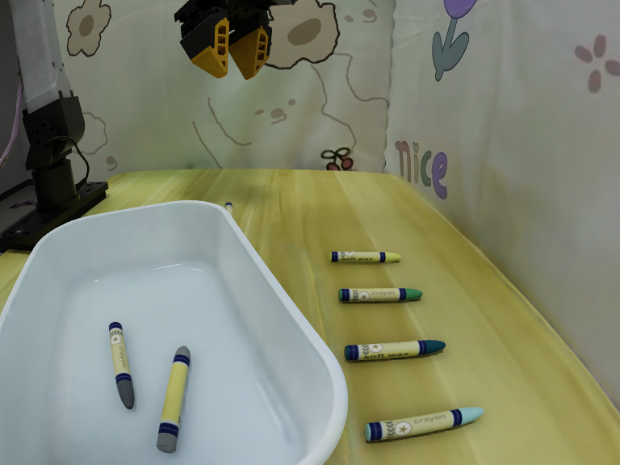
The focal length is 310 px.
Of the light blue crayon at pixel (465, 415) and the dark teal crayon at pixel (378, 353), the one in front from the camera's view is the light blue crayon.
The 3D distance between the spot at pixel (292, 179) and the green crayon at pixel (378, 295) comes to 13.5 in.
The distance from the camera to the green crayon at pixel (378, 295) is 9.4 in.
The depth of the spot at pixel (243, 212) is 15.5 in.
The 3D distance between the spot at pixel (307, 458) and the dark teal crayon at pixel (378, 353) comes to 4.6 in.
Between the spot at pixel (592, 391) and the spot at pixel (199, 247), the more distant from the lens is the spot at pixel (199, 247).
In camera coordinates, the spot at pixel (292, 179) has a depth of 21.1 in.
